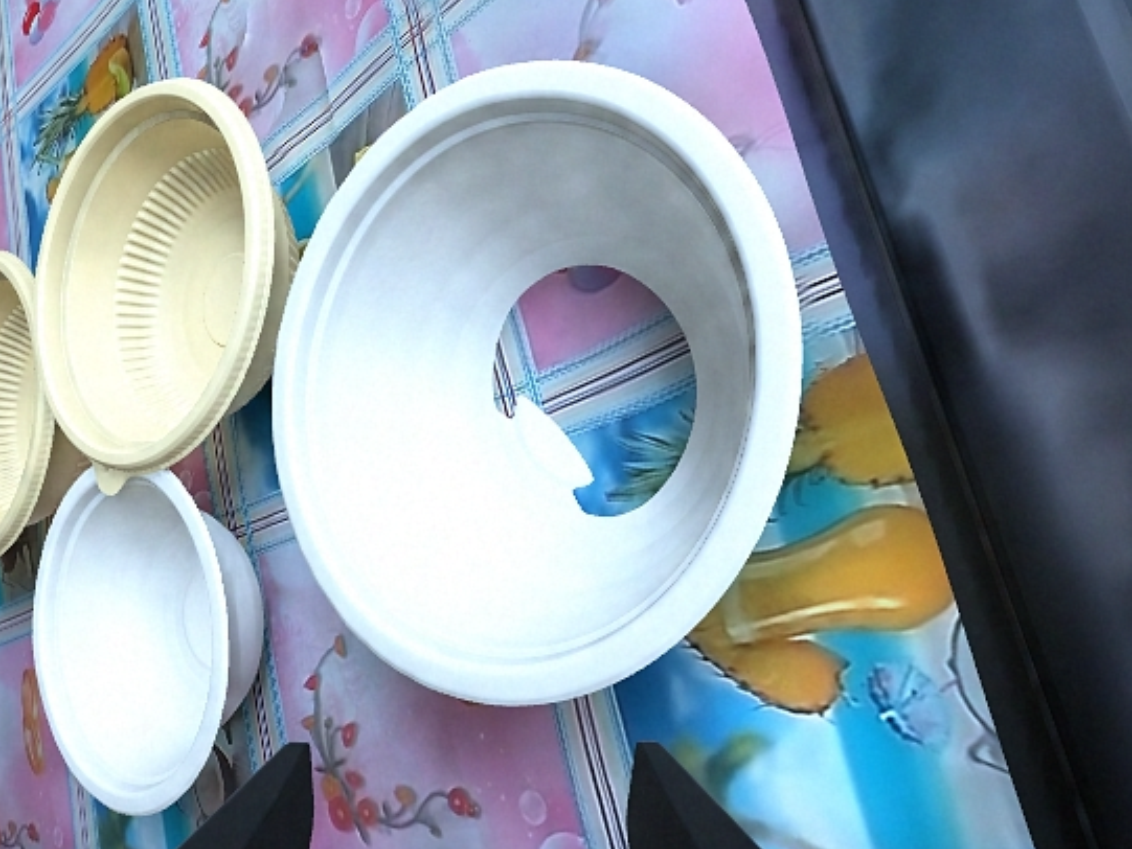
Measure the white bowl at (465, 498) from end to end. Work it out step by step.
Real size ~ 15.0 cm
Endpoints: (536, 60), (536, 704)
Apparent size = 704 - 60 = 644 px
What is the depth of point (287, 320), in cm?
23.8
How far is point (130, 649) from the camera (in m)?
0.356
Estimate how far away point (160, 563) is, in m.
0.359
